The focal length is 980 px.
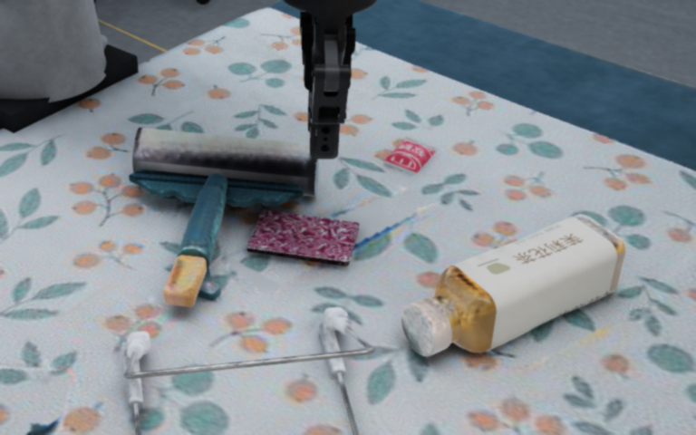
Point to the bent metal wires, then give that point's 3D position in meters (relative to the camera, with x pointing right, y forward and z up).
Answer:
[133, 396], at (-0.147, 0.670, -0.123)

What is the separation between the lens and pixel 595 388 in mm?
709

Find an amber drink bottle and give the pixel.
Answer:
(539, 281)

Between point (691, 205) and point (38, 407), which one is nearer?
point (38, 407)

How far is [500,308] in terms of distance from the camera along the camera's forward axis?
0.709 meters

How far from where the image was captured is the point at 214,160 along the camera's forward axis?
0.868 m

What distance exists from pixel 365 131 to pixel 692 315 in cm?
37.4

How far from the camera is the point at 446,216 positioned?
0.881 meters

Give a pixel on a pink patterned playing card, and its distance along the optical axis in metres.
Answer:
(300,236), 0.829 metres

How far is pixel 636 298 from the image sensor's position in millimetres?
795

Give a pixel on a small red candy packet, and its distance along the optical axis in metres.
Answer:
(418,155), 0.946 metres

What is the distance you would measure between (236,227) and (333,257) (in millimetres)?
99

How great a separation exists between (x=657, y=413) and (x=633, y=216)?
0.248 metres

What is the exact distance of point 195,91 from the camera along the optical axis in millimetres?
1047

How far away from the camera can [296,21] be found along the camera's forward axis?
120.7 cm

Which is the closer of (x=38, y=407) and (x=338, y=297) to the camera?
(x=38, y=407)

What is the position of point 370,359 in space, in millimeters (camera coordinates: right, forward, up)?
(16, 724, -105)

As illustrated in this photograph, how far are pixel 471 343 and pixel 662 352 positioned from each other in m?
0.151

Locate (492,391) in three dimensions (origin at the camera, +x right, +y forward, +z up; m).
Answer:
(0.104, 0.701, -0.125)

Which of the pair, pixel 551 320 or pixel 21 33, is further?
pixel 21 33

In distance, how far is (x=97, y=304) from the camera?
0.762m
